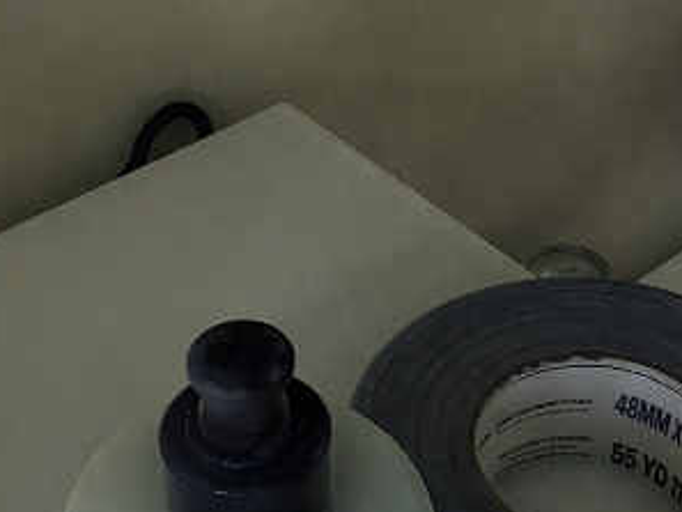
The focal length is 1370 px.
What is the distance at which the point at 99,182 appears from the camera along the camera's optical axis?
2.014 ft

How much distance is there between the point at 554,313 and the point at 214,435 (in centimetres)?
26.1

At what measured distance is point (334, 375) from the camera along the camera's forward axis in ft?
1.61

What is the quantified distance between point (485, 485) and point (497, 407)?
1.67 inches

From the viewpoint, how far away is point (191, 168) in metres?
0.58

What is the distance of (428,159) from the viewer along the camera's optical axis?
0.77 meters

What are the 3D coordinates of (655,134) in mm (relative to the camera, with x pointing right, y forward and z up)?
(215, 940, 83)

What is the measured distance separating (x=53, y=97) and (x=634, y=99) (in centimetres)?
44.9

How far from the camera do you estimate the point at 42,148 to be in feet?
1.91

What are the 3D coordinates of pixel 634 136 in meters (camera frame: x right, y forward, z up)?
(0.197, 0.922, 0.080)

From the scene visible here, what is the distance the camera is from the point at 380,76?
27.96 inches

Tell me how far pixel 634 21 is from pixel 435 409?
501 millimetres

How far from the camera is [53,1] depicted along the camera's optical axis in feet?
1.81

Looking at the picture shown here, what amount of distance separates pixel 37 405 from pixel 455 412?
15.7cm

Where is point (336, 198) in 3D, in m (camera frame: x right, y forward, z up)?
(-0.002, 0.570, 0.023)

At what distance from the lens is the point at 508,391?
42.7cm

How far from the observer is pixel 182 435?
205 mm
